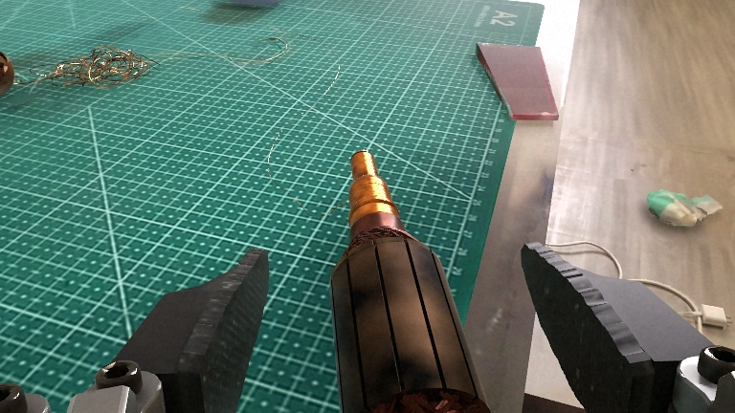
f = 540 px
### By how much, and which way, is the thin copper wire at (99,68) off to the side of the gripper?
Left by 6.0 inches.

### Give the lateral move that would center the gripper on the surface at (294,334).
Left by 1.1 inches.

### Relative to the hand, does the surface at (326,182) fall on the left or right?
Left.

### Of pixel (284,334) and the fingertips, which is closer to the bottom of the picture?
Pixel (284,334).

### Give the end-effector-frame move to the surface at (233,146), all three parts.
Left by 2.6 inches, up by 0.4 inches, forward by 4.4 inches.

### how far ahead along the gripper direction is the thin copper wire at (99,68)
7.2 inches.

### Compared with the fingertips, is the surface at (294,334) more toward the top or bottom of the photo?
Bottom.

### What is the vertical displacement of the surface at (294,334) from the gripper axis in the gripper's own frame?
Down by 1.1 inches.

